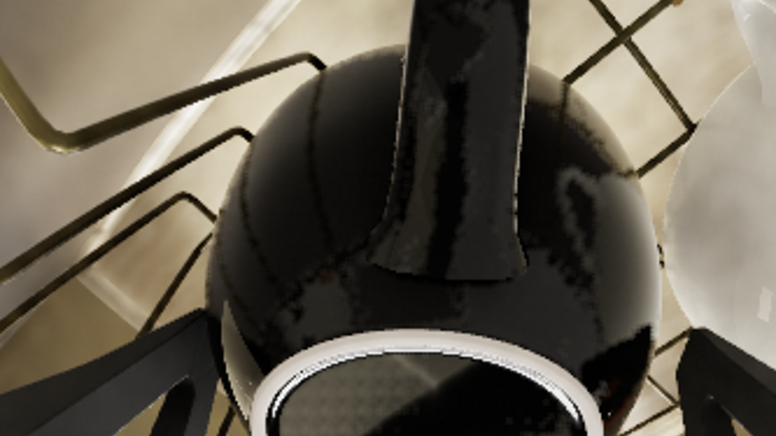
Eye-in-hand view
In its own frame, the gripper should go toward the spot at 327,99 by 0.023 metres left and 0.047 metres up.
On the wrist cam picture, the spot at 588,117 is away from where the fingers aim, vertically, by 0.041 metres up.
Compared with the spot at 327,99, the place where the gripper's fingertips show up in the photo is lower.
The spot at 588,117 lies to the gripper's right.
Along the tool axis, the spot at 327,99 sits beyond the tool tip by 0.015 metres.
